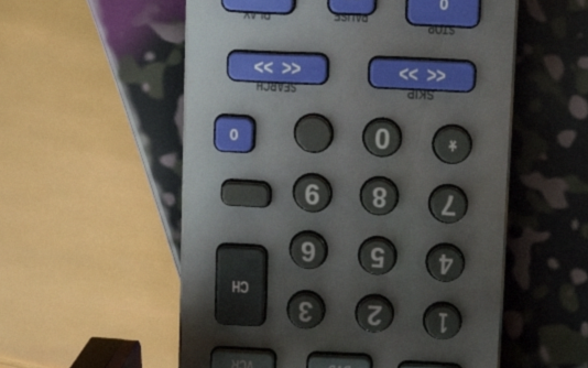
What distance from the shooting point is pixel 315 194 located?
15.9 cm

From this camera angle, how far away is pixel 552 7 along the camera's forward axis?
0.566 ft

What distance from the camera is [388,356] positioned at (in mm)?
163

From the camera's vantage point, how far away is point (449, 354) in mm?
162

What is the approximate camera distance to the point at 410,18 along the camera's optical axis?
0.503 feet

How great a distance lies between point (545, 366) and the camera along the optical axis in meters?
0.175

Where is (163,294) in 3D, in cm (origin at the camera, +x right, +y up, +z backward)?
(-3.1, -2.6, -25.6)

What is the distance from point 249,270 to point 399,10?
0.149ft

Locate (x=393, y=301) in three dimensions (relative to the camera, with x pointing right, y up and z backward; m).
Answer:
(0.015, -0.018, -0.162)

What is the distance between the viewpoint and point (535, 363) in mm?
175

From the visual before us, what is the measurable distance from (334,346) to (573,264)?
43 millimetres

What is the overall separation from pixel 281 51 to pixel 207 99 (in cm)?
1.3

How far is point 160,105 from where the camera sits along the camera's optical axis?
17.7 cm

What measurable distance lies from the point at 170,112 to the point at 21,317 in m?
0.103

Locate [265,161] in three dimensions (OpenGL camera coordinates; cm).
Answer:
(-0.4, 0.3, -16.1)

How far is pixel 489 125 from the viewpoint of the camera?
0.155 metres
